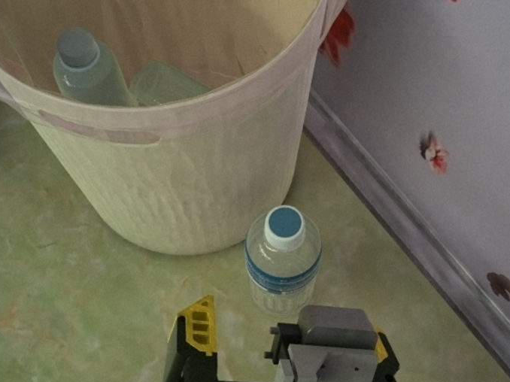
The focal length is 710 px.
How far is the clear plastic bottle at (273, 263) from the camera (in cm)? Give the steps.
Physical size ≈ 6.1 cm
Opposite edges: (245, 263), (320, 263)
Size in pixels = 320 − 245 = 75 px
Distance from the camera = focal length × physical size ÷ size in pixels = 710 × 6.1 ÷ 75 = 57.7 cm
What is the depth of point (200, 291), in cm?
69.1
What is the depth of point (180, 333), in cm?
44.8
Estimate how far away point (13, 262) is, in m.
0.700
